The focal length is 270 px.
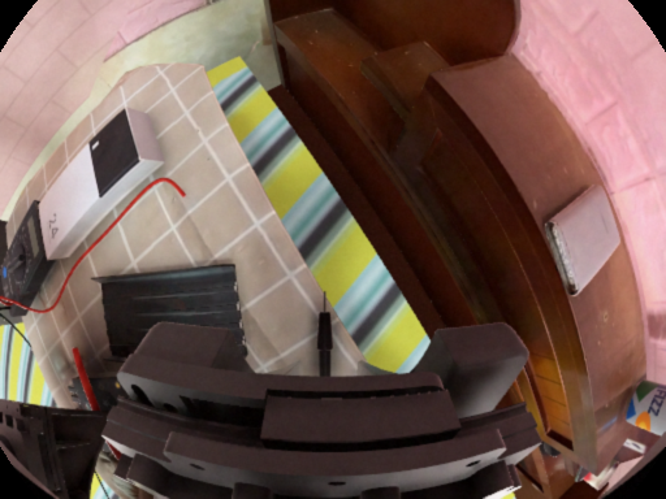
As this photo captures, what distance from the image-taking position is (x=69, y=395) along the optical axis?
14.6 cm

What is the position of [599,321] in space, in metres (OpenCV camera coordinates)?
(0.258, 0.070, 0.159)

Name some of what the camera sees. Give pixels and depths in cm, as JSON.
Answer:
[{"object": "power bank", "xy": [575, 228], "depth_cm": 14.6}, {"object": "white rectangular box", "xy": [107, 170], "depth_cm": 13.9}, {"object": "red test probe", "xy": [83, 380], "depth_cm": 12.2}, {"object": "black test probe", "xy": [325, 343], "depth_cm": 15.1}, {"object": "black multimeter", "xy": [33, 251], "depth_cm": 13.4}]

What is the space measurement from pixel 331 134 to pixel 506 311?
47.9 centimetres

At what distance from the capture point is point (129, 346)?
0.499 feet

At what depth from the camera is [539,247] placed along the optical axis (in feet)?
0.57

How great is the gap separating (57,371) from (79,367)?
0.331ft

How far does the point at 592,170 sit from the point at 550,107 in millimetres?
79

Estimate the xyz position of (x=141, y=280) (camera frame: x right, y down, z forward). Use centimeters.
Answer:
(-13.9, 2.2, 15.8)

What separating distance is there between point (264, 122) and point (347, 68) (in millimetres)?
161

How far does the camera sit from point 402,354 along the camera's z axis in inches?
14.67

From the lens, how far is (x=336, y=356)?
0.528 feet

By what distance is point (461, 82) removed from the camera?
17.6cm

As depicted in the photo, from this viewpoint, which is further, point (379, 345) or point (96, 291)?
point (379, 345)

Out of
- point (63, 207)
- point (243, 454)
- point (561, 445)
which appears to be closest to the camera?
point (243, 454)

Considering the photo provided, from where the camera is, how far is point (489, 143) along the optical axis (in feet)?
0.56

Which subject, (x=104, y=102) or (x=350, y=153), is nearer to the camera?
(x=104, y=102)

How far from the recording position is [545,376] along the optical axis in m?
0.26
